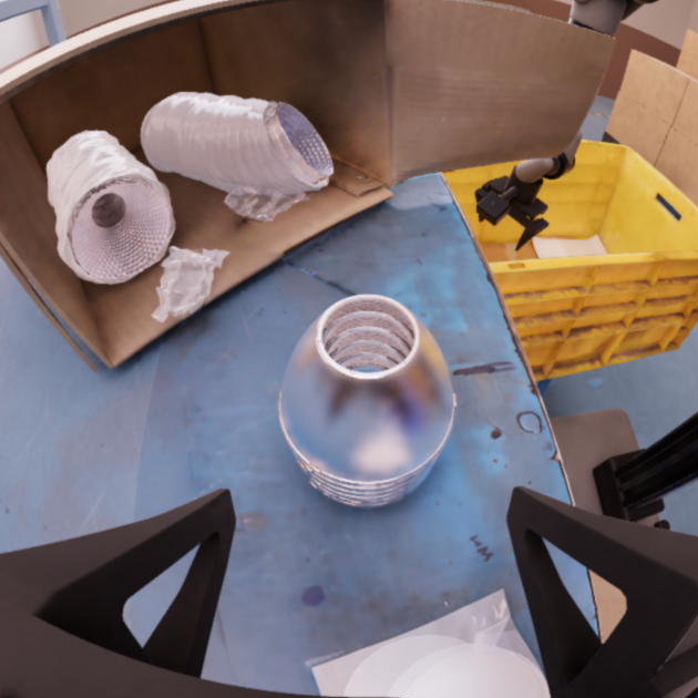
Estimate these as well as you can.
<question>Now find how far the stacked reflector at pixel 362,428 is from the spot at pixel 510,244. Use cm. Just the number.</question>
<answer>90.9</answer>
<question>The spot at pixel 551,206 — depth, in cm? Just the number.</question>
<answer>79.0</answer>
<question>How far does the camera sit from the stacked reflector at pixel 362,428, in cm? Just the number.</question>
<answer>11.2</answer>
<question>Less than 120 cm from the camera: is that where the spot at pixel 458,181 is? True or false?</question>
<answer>true</answer>
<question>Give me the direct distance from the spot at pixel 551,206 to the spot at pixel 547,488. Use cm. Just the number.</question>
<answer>84.9</answer>
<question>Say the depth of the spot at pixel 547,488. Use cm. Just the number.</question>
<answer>16.5</answer>
